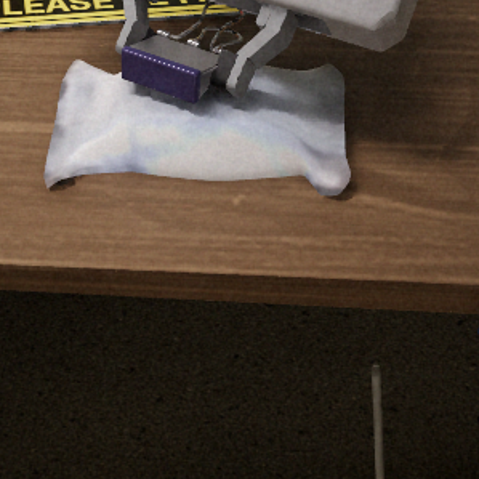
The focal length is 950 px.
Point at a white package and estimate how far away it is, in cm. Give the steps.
Location: (144, 132)
Endpoints: (54, 127), (344, 129)
Size in the image = sqrt((344 - 54)^2 + (129 - 127)^2) = 290 px
Actual size: about 15.7 cm
Distance from the camera = focal length * actual size / size in the image = 950 * 15.7 / 290 = 51.4 cm
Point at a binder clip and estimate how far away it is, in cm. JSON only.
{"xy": [148, 63], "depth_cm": 47.8}
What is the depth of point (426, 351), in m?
1.660
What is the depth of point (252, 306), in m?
1.744
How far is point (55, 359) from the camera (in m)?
1.636
